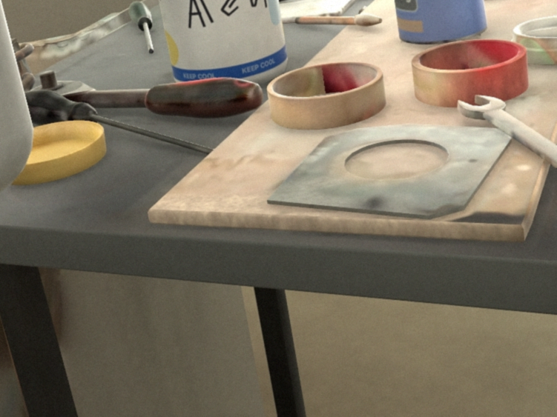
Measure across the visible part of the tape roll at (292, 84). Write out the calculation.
True span ~ 8.2 cm
Opposite edges: (269, 104), (384, 87)
Apparent span = sqrt((384 - 269)**2 + (104 - 87)**2) = 116 px
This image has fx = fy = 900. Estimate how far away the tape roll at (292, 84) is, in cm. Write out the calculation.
Depth = focal length * true span / apparent span = 900 * 8.2 / 116 = 63.6 cm
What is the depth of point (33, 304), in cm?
80.8
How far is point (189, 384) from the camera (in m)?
1.30
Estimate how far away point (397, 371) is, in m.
1.68
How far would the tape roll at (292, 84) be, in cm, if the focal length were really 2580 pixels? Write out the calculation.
Depth = focal length * true span / apparent span = 2580 * 8.2 / 116 = 182.4 cm
